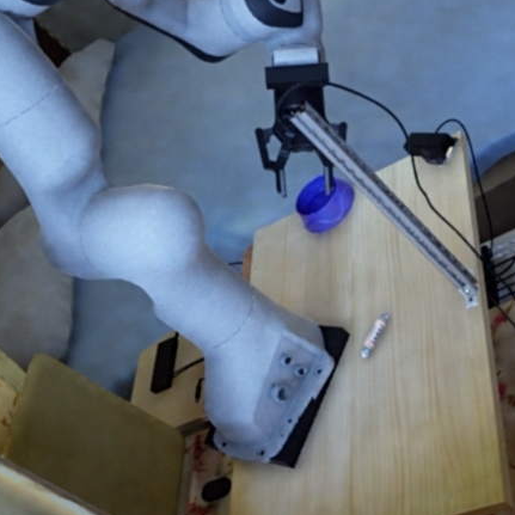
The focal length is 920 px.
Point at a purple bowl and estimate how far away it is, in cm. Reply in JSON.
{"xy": [314, 206], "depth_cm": 151.6}
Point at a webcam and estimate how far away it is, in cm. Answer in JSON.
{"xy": [443, 148], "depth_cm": 134.2}
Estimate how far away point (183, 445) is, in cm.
175.0
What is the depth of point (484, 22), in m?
1.961
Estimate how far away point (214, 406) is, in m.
1.242
